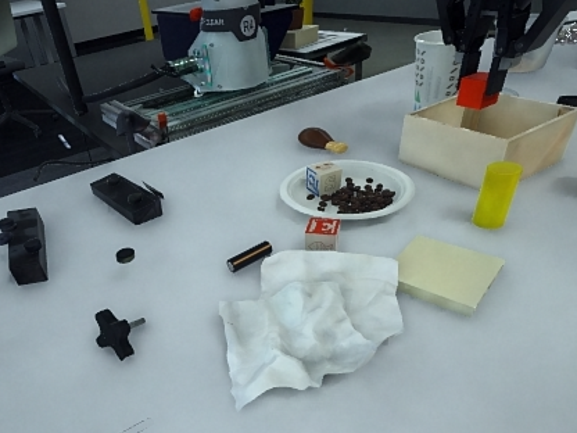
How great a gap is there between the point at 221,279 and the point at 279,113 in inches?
19.16

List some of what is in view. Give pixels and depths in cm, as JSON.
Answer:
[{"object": "white plate", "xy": [382, 175], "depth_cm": 57.0}, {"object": "white tissue", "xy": [282, 319], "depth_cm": 35.3}]

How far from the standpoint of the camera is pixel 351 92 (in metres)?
0.91

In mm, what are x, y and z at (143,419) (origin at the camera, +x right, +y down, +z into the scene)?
(-105, 146, 272)

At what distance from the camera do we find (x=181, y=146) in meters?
0.72

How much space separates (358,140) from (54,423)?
1.845ft

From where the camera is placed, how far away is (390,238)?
467 mm

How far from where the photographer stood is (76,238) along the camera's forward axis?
19.01 inches

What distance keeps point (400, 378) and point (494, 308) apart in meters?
0.11

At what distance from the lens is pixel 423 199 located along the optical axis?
0.54 m

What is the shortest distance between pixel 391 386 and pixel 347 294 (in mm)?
95

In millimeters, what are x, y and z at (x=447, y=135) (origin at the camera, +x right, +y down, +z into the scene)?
(170, -82, 557)

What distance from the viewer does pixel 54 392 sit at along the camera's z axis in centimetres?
29.0

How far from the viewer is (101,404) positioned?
0.923 ft

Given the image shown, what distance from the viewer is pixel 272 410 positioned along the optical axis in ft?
0.93
